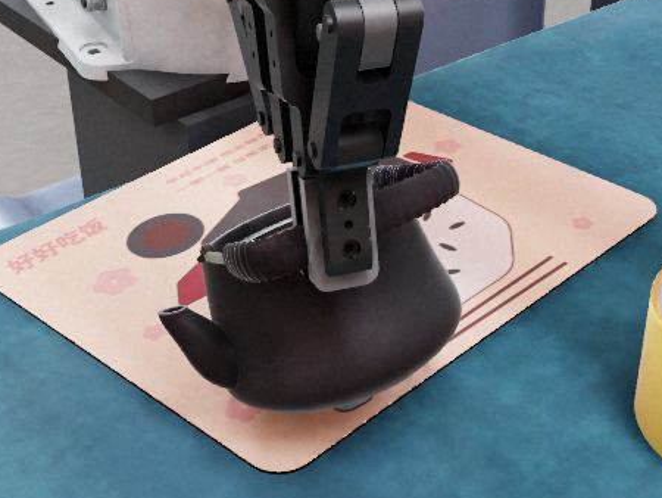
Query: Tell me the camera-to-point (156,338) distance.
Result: Around 0.540 metres.
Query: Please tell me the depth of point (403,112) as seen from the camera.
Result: Around 0.365 metres.
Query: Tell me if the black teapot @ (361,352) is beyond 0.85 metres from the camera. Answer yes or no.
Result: No.
